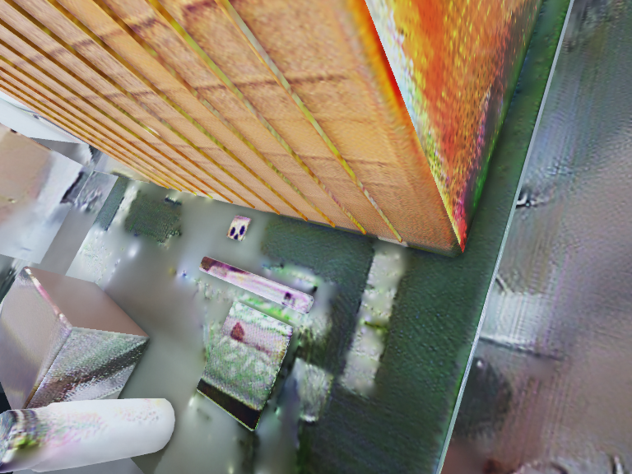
closest to lens, the white flask located at column 40, row 439 or the pink packet located at column 252, row 282 ... white flask
measured depth of the spotted block located at column 241, row 228 (centimeters) ... 56
proximity winner the point at column 394, row 2 vs the green packet located at column 258, row 359 ... point at column 394, row 2
depth reading for the point at column 234, row 137 (centimeters) ... 32
the point at column 28, row 308 depth from viewpoint (centimeters) ... 55
the point at column 433, row 251 camera range (centimeters) ... 40
depth to the point at column 211, row 107 (centimeters) ... 28
